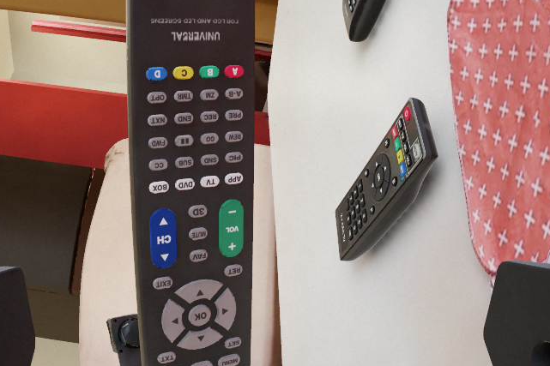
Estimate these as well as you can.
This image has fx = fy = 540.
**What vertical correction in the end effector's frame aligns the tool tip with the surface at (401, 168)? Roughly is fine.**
5 centimeters down

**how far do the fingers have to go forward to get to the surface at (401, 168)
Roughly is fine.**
24 centimeters

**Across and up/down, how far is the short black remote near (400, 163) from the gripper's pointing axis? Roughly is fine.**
10 centimeters right, 5 centimeters down

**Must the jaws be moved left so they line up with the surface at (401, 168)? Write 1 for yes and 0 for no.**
0

